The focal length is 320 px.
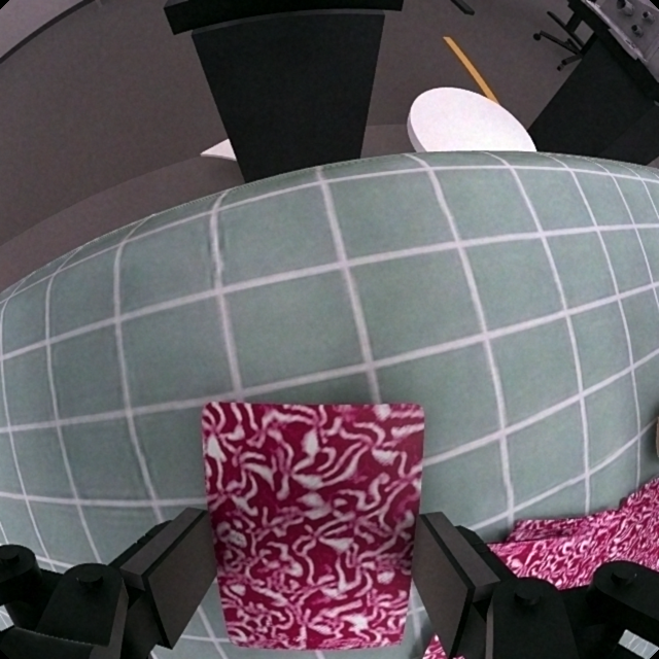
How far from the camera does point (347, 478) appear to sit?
74 mm

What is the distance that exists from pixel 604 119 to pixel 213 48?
49.4 cm

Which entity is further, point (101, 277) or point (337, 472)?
point (101, 277)

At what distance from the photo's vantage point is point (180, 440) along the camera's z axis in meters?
0.104

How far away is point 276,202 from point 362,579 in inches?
5.28

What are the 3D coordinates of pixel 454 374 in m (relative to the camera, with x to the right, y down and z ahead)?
(0.046, 0.016, 0.110)

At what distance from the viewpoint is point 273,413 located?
0.247 ft

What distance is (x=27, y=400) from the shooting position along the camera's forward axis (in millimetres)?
103

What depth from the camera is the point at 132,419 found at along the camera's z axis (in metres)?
0.104

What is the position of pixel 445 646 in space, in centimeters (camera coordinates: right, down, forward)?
(2.4, 6.5, 3.8)

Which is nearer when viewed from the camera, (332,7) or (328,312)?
(328,312)

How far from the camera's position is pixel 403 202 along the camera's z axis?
119mm

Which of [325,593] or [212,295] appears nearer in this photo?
[325,593]

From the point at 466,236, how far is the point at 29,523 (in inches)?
10.42

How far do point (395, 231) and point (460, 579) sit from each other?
0.112 metres

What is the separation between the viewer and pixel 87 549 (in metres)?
0.094

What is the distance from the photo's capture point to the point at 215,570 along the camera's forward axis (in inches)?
2.65
